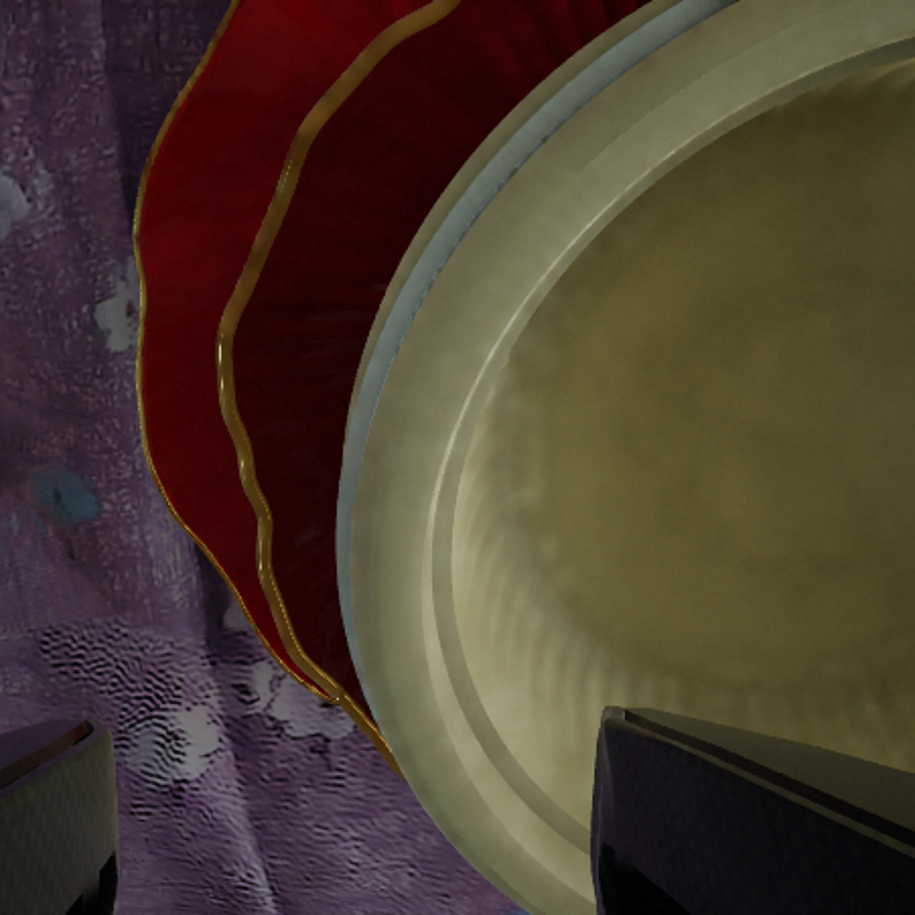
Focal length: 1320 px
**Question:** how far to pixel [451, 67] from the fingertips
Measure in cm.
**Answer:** 12.6

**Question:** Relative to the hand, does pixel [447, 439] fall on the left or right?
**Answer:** right

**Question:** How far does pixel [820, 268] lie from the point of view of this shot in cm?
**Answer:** 19.8

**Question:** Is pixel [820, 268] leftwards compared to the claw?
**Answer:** no

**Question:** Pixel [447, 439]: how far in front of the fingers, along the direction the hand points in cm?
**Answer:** 6.3

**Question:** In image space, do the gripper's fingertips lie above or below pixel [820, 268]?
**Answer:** below

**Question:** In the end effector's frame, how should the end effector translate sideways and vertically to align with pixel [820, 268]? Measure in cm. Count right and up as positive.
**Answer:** 7.2, 2.8

